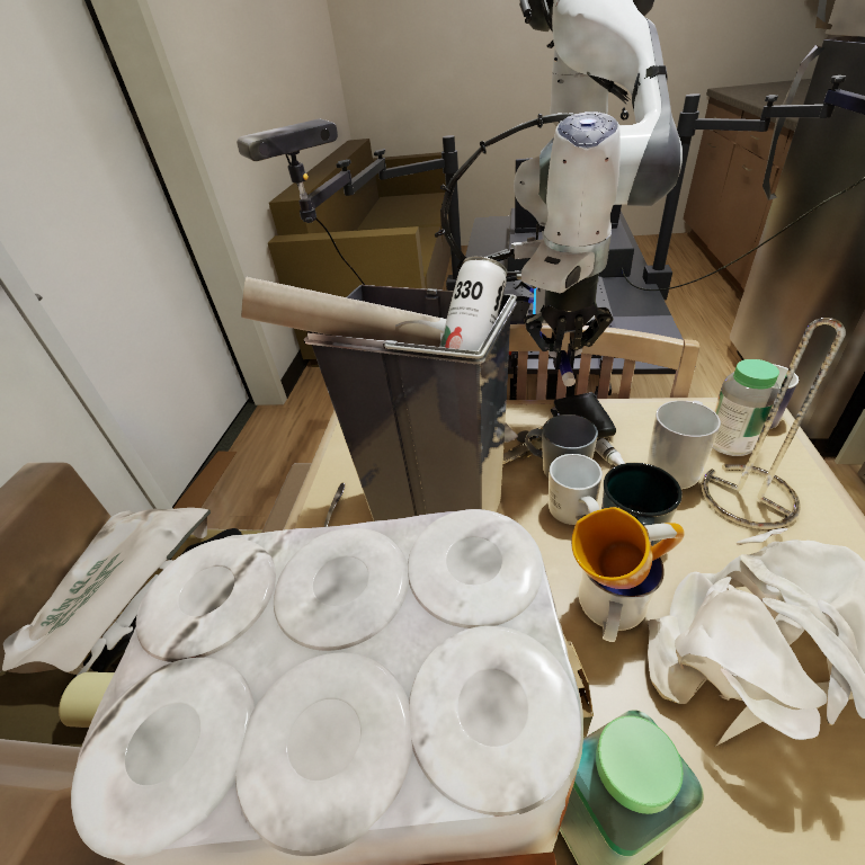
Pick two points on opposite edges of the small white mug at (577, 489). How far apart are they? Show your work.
Physical size: about 7.5 cm
Endpoints: (548, 489), (600, 489)
Apparent size = 600 - 548 = 52 px
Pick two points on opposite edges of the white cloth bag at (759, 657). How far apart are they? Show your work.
Physical size: about 18.6 cm
Endpoints: (751, 554), (765, 722)
Apparent size = sqrt((765 - 751)^2 + (722 - 554)^2) = 169 px
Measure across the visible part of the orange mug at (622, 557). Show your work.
Physical size: about 8.3 cm
Endpoints: (614, 587), (633, 517)
Apparent size = sqrt((633 - 614)^2 + (587 - 517)^2) = 73 px
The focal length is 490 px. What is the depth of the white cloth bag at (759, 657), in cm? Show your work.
Depth = focal length * physical size / apparent size = 490 * 18.6 / 169 = 53.9 cm
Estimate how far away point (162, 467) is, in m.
1.92
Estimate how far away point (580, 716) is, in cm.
29.9
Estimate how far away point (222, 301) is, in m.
2.13
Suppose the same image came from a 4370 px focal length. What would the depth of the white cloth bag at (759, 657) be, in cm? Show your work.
Depth = focal length * physical size / apparent size = 4370 * 18.6 / 169 = 481.0 cm
